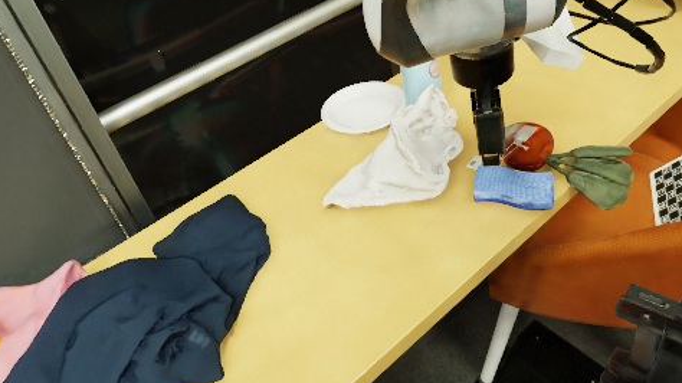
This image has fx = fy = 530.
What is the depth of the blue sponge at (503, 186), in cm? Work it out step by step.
Actual size ≈ 11.1 cm
Edges: (473, 183), (553, 192)
Apparent size = √((553 − 473)² + (192 − 183)²) = 81 px
Distance from the camera = focal length × actual size ÷ apparent size = 530 × 11.1 ÷ 81 = 72.6 cm
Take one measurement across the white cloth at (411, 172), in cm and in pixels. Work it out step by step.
Actual size ≈ 13.1 cm
Edges: (378, 144), (438, 195)
Apparent size = √((438 − 378)² + (195 − 144)²) = 79 px
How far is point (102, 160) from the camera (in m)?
0.862
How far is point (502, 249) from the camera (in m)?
0.715
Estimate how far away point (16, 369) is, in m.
0.632
